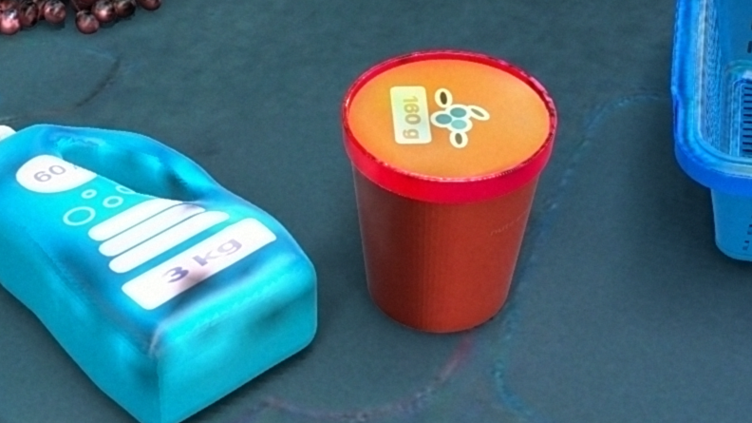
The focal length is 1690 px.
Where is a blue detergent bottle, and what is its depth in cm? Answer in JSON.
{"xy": [98, 278], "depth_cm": 89.5}
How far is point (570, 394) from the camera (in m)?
0.936
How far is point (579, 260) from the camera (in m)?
1.014
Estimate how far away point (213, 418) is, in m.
0.925
